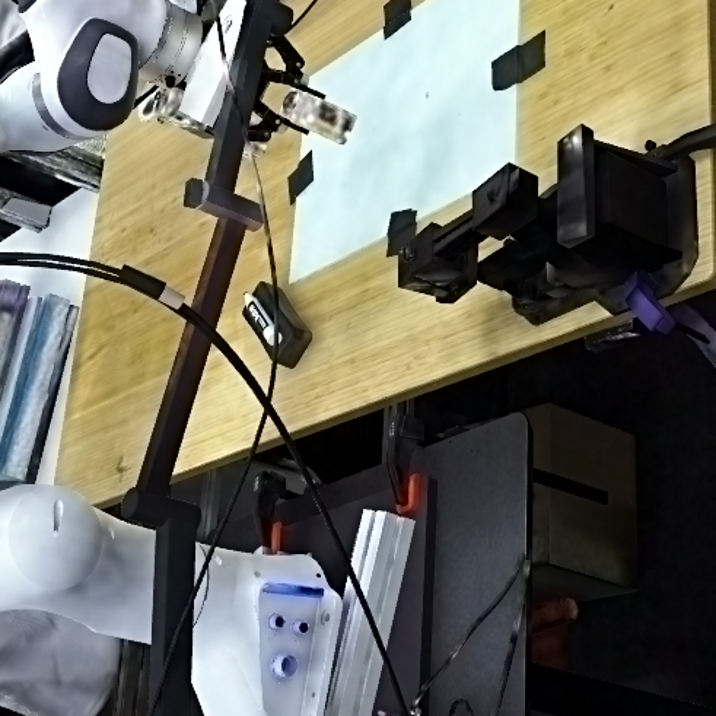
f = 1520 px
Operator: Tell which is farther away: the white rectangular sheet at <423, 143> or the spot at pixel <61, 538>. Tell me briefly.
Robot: The white rectangular sheet at <423, 143>, I'd say.
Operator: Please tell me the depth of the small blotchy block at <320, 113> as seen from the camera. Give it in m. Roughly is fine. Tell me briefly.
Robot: Roughly 1.7 meters.
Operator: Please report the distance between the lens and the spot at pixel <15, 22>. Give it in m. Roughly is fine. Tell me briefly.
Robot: That's 3.1 meters.
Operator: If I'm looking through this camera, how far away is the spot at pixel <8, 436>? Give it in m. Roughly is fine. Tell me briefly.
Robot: Looks like 2.4 meters.
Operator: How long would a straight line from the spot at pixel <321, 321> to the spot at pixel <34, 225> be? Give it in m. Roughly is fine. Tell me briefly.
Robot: Estimated: 1.1 meters.
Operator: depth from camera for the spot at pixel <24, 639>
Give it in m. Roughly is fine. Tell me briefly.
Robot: Roughly 2.1 meters.
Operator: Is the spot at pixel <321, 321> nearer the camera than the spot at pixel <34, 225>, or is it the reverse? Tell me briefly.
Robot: The spot at pixel <321, 321>, by the look of it.
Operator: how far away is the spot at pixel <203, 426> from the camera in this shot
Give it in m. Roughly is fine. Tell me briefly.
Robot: Its depth is about 1.9 meters.
